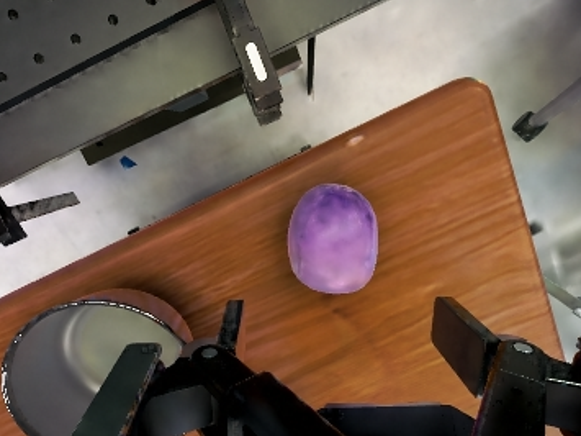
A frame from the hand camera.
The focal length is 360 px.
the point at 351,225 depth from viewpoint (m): 0.201
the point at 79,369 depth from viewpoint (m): 0.261
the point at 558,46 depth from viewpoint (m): 1.012
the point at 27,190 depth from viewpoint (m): 0.950
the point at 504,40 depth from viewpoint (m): 0.994
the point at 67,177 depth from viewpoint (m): 0.954
